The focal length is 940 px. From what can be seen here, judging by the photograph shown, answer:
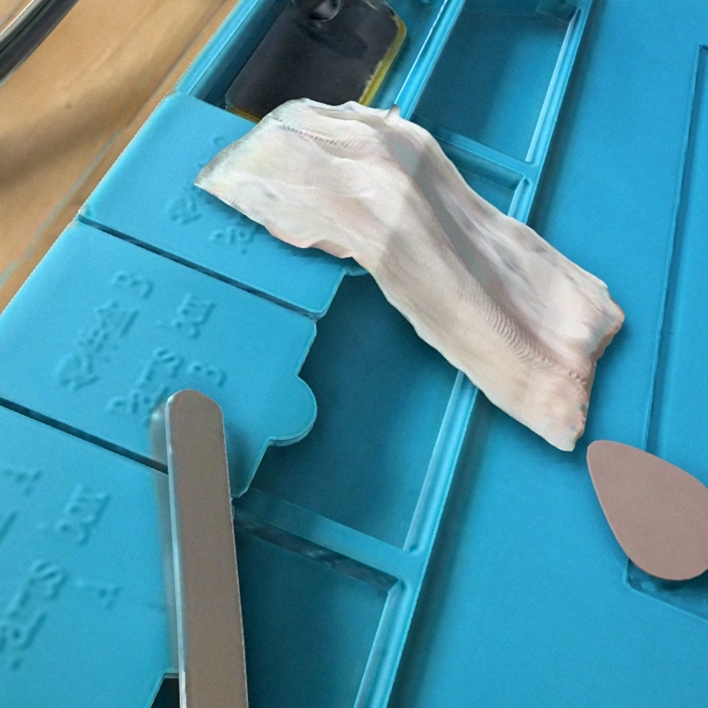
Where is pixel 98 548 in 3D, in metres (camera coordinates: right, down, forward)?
(-0.038, 0.029, 0.140)

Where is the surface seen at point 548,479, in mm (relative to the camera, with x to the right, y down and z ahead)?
(38, 25, 185)

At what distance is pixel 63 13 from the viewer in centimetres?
20.8

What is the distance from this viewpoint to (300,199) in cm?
18.6

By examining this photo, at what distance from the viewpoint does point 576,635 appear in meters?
0.167

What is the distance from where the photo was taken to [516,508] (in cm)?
17.9

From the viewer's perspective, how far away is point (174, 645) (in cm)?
13.5

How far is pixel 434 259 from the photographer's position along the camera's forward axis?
0.192 metres

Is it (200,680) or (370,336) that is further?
(370,336)

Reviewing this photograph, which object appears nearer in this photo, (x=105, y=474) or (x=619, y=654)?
(x=105, y=474)

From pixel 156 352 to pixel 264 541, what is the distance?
0.037m

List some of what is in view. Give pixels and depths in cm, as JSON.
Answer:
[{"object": "white cloth", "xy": [540, 311], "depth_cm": 20.2}, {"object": "pry pick", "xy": [666, 502], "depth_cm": 18.5}, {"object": "tweezers", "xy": [201, 617], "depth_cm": 13.4}]

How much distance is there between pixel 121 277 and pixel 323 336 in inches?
1.69

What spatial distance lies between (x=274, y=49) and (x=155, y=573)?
0.473ft

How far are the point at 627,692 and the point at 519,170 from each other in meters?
0.122

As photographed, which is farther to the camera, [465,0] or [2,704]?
[465,0]

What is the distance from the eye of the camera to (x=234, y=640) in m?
0.134

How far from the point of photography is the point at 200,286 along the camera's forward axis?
173 mm
